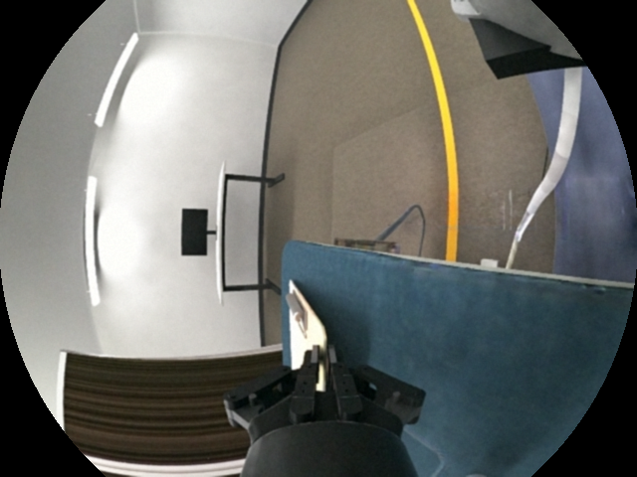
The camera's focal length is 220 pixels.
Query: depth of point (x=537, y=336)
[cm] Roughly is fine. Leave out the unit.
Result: 7
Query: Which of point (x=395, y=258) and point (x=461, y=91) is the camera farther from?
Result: point (x=461, y=91)
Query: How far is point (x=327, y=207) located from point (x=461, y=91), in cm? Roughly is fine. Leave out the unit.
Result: 121
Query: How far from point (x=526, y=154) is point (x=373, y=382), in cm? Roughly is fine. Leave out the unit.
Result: 86
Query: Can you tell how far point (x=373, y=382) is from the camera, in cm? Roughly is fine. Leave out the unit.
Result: 13
